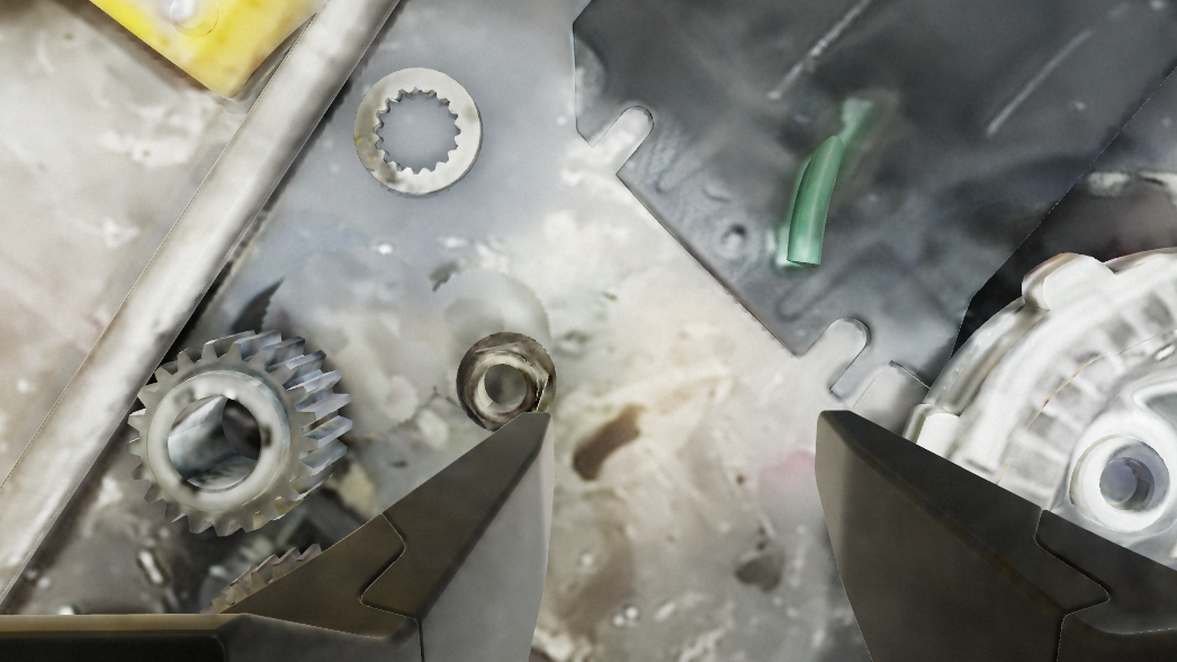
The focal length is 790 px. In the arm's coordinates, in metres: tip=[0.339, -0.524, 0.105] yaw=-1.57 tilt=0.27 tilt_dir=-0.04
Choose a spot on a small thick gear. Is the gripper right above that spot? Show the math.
Small thick gear: at (230, 495)
Where the gripper would land: (658, 374)
Error right in the image ~ -0.083 m
Error up in the image ~ -0.018 m
Image right, in the arm's axes = (cos(yaw), sin(yaw)) = (cos(-1.57), sin(-1.57)) = (0.001, -1.000)
Image up, in the arm's axes = (-sin(yaw), cos(yaw)) = (1.000, 0.001)
Move = error right * image right + error up * image up = -0.083 * (0.001, -1.000) + (-0.018) * (1.000, 0.001) = (-0.018, 0.083) m
Goal = tip + move = (0.339, -0.524) + (-0.018, 0.083) = (0.321, -0.441) m
Distance to move = sqrt((-0.018)**2 + 0.083**2) = 0.085 m
Lined up (within 0.02 m)? 0.085 >= 0.02, so no
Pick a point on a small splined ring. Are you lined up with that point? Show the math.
Small splined ring: at (465, 107)
Where the gripper would land: (658, 374)
Error right in the image ~ -0.042 m
Error up in the image ~ 0.059 m
Image right, in the arm's axes = (cos(yaw), sin(yaw)) = (cos(-1.57), sin(-1.57)) = (0.001, -1.000)
Image up, in the arm's axes = (-sin(yaw), cos(yaw)) = (1.000, 0.001)
Move = error right * image right + error up * image up = -0.042 * (0.001, -1.000) + 0.059 * (1.000, 0.001) = (0.059, 0.042) m
Goal = tip + move = (0.339, -0.524) + (0.059, 0.042) = (0.398, -0.482) m
Distance to move = sqrt(0.059**2 + 0.042**2) = 0.072 m
Lined up (within 0.02 m)? 0.072 >= 0.02, so no
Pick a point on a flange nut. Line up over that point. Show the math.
Flange nut: at (468, 390)
Where the gripper would land: (658, 374)
Error right in the image ~ -0.040 m
Error up in the image ~ -0.001 m
Image right, in the arm's axes = (cos(yaw), sin(yaw)) = (cos(-1.57), sin(-1.57)) = (0.001, -1.000)
Image up, in the arm's axes = (-sin(yaw), cos(yaw)) = (1.000, 0.001)
Move = error right * image right + error up * image up = -0.040 * (0.001, -1.000) + (-0.001) * (1.000, 0.001) = (-0.001, 0.040) m
Goal = tip + move = (0.339, -0.524) + (-0.001, 0.040) = (0.338, -0.484) m
Distance to move = sqrt((-0.001)**2 + 0.040**2) = 0.040 m
Already lined up (within 0.02 m)? 0.040 >= 0.02, so no
